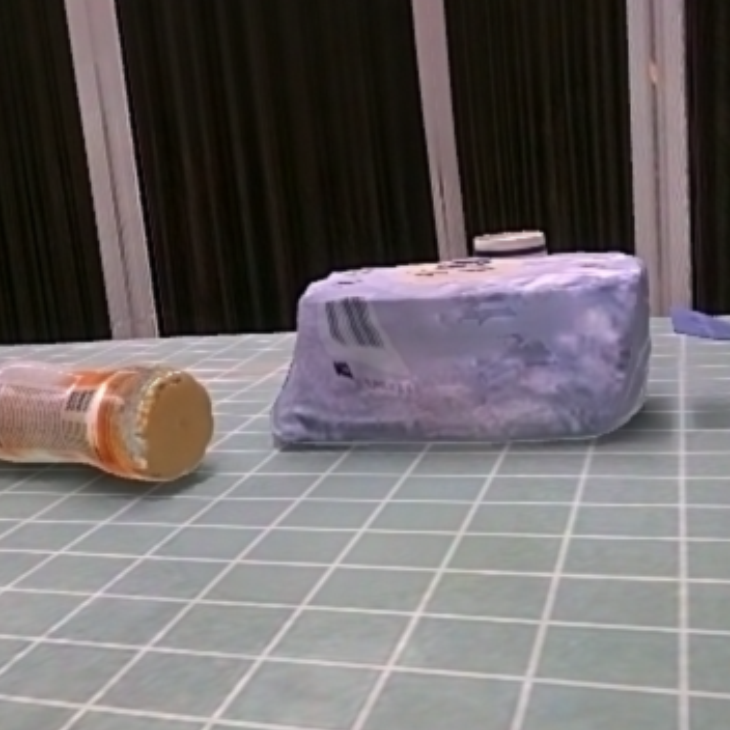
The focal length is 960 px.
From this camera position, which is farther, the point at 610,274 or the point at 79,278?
the point at 79,278

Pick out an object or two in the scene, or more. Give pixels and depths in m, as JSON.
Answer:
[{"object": "purple tissue pack", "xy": [461, 363], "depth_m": 0.558}, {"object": "orange drink bottle", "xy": [125, 401], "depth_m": 0.524}]

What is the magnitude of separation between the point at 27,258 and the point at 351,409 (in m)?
0.977

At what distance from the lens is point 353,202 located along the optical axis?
1340mm

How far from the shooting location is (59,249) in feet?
4.364

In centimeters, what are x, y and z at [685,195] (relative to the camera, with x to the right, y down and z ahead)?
(31.2, -16.5, 92.3)

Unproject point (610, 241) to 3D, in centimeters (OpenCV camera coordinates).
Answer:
(26.6, -13.4, 102.8)

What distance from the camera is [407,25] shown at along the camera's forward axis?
1.326 meters

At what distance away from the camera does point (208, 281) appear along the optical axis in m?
1.280

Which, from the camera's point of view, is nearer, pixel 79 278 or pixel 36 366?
pixel 36 366

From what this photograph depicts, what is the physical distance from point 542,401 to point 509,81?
74.1cm

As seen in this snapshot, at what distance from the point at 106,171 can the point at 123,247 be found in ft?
0.326

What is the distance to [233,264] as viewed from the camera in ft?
4.232

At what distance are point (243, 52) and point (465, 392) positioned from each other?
2.750 feet

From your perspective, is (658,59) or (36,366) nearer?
(36,366)

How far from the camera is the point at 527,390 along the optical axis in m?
0.550

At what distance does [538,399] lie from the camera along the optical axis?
0.548 meters

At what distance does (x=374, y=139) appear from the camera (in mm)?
1335
